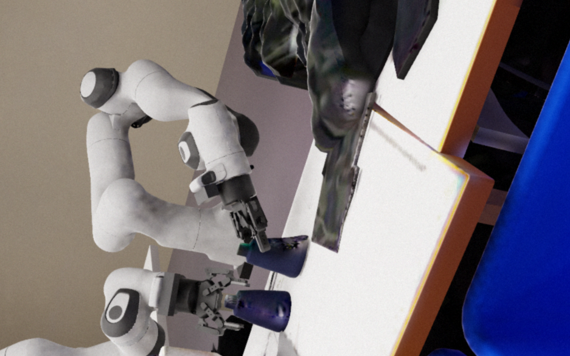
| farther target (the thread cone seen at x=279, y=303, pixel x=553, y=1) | Pixel x=553, y=1. |
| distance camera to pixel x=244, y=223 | 1.5 m. |
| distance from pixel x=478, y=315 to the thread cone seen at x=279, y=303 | 0.5 m. |
